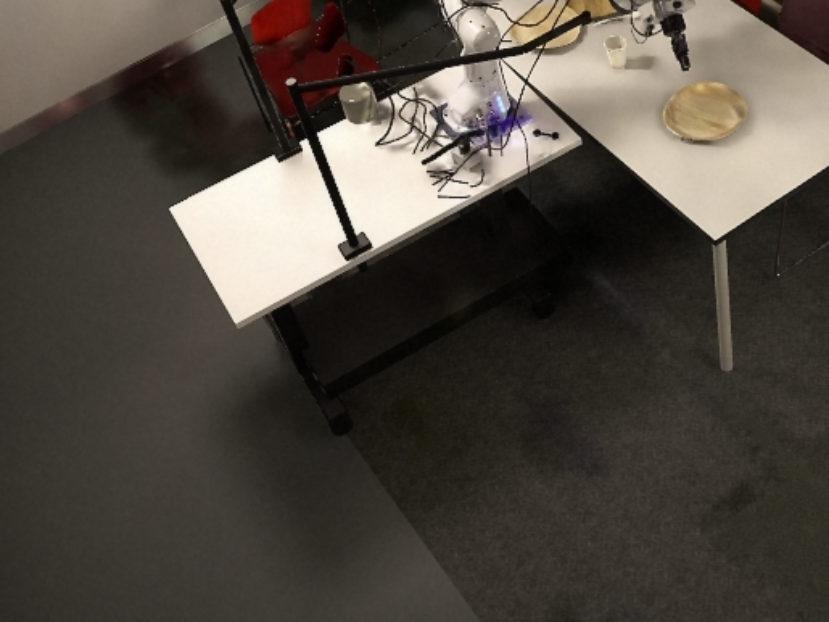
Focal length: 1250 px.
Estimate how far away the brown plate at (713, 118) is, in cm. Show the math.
True size ~ 26.4 cm
Edge pixels: (663, 111), (748, 111)
Apparent size = 748 - 663 = 85 px
Distance = focal length * true size / apparent size = 1250 * 26.4 / 85 = 388.2 cm
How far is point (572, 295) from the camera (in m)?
4.479
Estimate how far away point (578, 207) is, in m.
4.763
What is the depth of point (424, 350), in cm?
442.2
